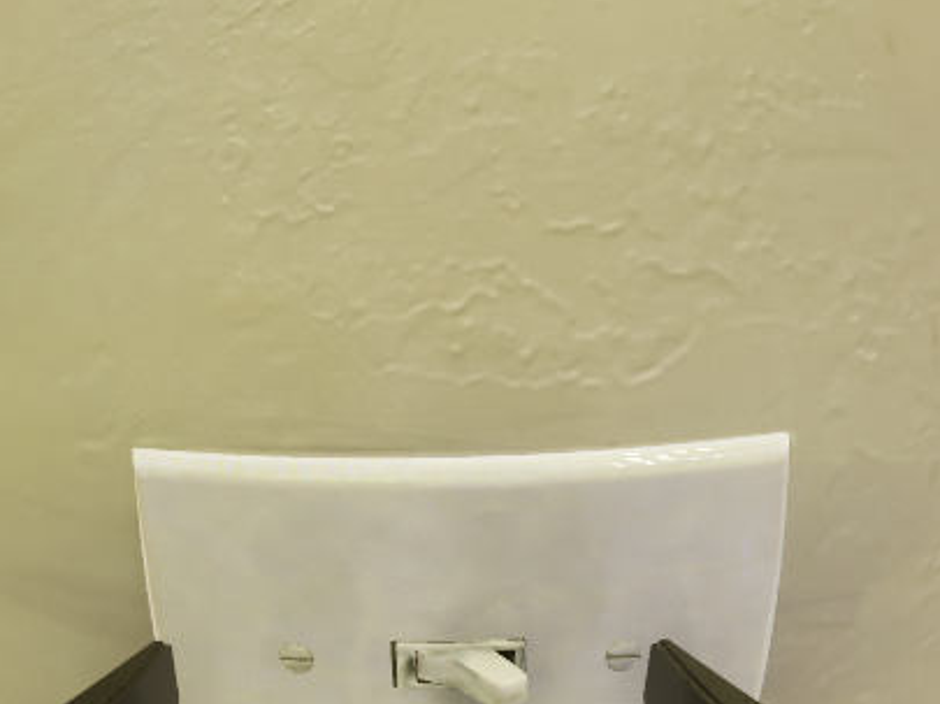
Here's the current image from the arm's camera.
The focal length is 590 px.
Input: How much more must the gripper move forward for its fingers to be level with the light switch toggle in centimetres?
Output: ~0.8cm
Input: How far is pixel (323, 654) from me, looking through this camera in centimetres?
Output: ~9.5cm
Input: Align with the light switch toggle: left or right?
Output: Right
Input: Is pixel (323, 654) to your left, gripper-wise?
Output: Yes
